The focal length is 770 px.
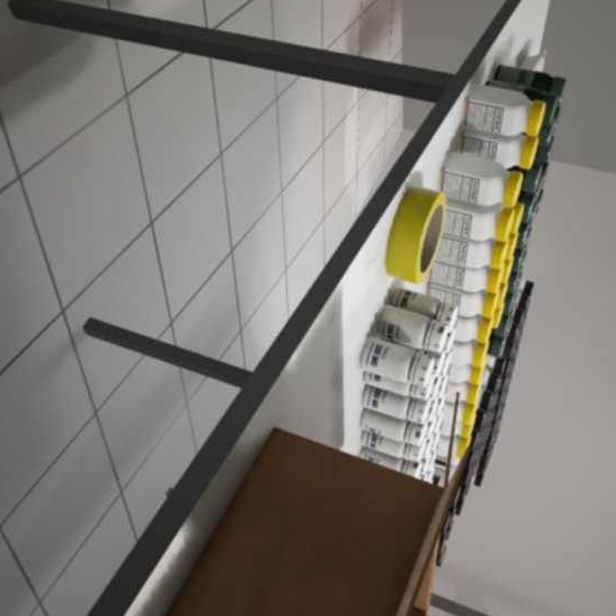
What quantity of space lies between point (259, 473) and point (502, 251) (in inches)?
20.86

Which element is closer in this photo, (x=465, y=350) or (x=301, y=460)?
(x=301, y=460)

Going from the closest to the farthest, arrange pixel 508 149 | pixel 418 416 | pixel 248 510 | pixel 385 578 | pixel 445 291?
pixel 385 578 < pixel 248 510 < pixel 418 416 < pixel 508 149 < pixel 445 291

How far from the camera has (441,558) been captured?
4.787 ft

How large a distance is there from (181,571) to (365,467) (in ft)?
0.538

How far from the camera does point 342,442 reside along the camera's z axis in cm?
90.5

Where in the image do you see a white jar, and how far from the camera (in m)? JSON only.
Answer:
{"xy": [381, 350], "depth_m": 0.857}

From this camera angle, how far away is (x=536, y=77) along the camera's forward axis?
3.702 feet

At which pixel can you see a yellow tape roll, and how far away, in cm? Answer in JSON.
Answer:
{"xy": [422, 204], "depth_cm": 83.1}

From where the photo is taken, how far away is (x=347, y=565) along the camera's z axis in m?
0.571

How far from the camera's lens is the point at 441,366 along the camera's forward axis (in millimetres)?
924

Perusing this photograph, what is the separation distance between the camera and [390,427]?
0.937 metres

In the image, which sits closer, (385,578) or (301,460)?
(385,578)

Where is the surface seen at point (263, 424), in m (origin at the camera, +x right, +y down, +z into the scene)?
(-0.036, 0.095, 0.635)

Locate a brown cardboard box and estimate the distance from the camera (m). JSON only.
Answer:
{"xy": [324, 559], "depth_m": 0.575}

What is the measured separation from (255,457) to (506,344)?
3.873ft

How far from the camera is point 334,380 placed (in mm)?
798

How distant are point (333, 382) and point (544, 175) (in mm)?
632

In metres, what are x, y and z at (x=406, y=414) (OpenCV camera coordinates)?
(0.117, 0.126, 0.914)

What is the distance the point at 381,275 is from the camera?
2.811 ft
